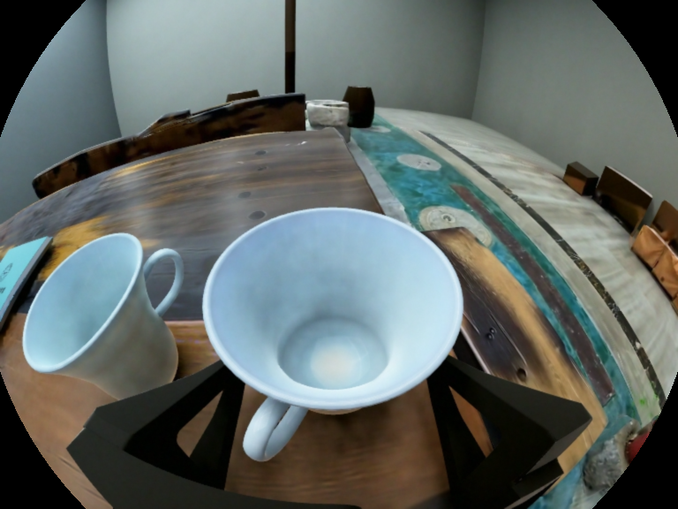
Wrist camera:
Input: How far are you from the white cup near (319,346)? Measure from the fingertips. Answer in cm. No need to be exact. Digits only.
Output: 3
Input: With respect to the gripper, is the spot at (256,266) located on the left or on the right?
Output: left
Input: For the spot at (402,281), what's the left/right correction for the gripper, in cm? No need to be exact.
Output: right: 3
